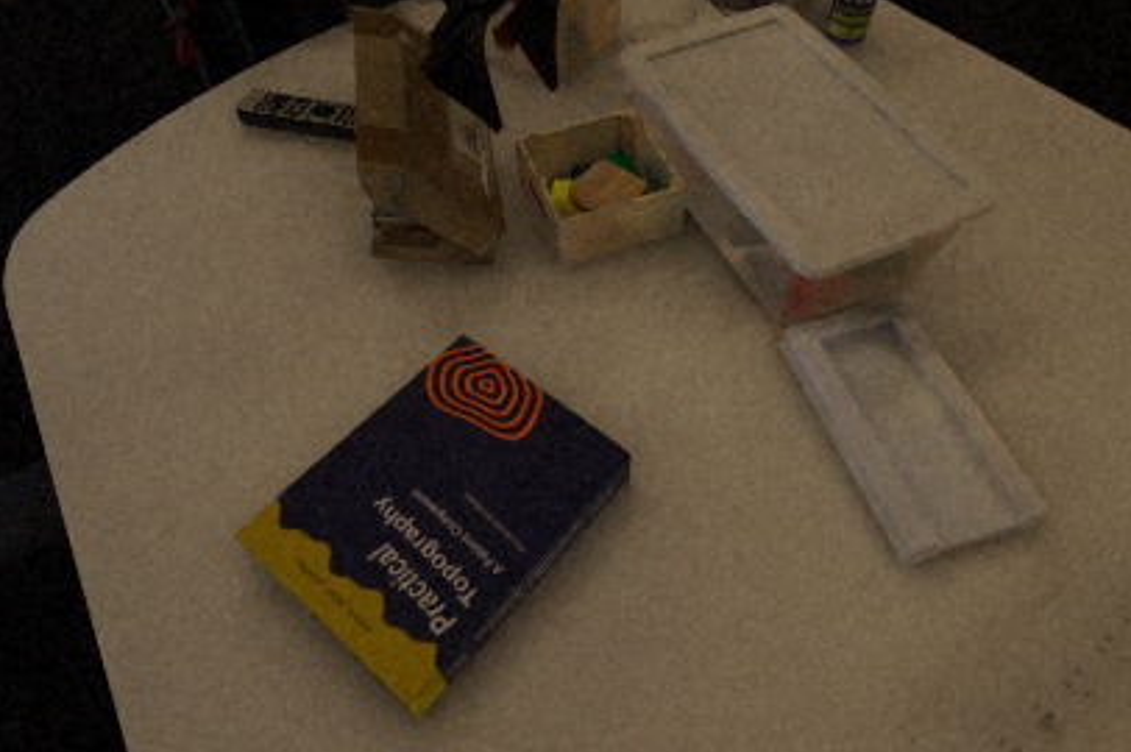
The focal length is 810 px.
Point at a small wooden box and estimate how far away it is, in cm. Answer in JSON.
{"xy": [667, 199], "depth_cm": 78.1}
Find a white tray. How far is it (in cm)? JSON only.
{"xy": [901, 385], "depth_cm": 69.6}
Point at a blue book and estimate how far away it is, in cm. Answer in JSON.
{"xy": [402, 488], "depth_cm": 61.3}
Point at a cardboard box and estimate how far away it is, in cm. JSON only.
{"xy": [410, 137], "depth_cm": 73.9}
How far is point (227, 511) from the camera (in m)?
0.66
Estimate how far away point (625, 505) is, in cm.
65.2
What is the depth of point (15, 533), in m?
0.80
